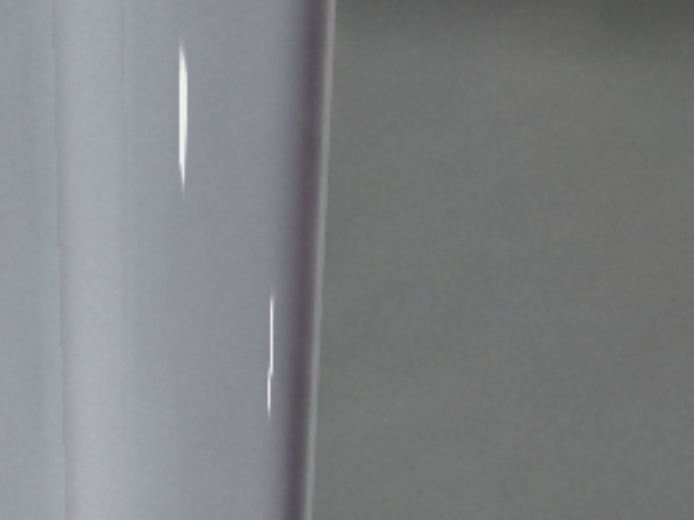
Out of the point at (458, 250) and the point at (87, 443), closest to the camera is the point at (87, 443).
Seen from the camera, the point at (362, 6) lies at a depth of 8.4 inches.
The estimated depth of the point at (315, 211) from the camera is 2.6 inches.
distance from the point at (232, 16) to the point at (315, 211) is roughly 0.4 inches
The estimated depth of the point at (539, 50) from the camera is 8.2 inches.
In camera coordinates, the point at (232, 16) has a depth of 2.4 inches.
